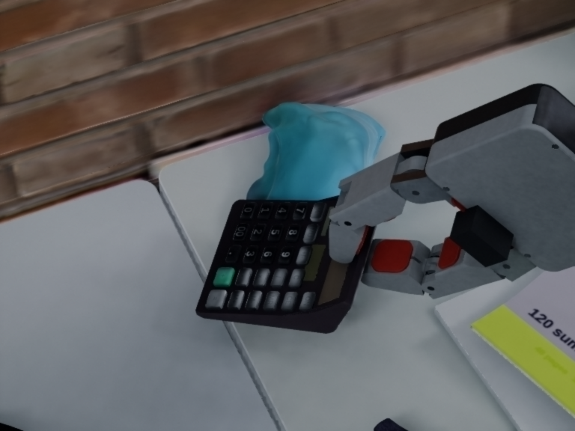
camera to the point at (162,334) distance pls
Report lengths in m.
The estimated depth of the point at (162,334) from the camera is 1.69 m.
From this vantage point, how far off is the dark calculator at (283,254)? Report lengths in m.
The dark calculator at (283,254) sits 1.63 m from the camera.
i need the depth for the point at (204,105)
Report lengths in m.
The z-distance from the camera to the point at (204,105) is 1.78 m.
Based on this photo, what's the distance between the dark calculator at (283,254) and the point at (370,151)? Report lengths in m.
A string stretched from the dark calculator at (283,254) to the point at (370,151) would measure 0.18 m.
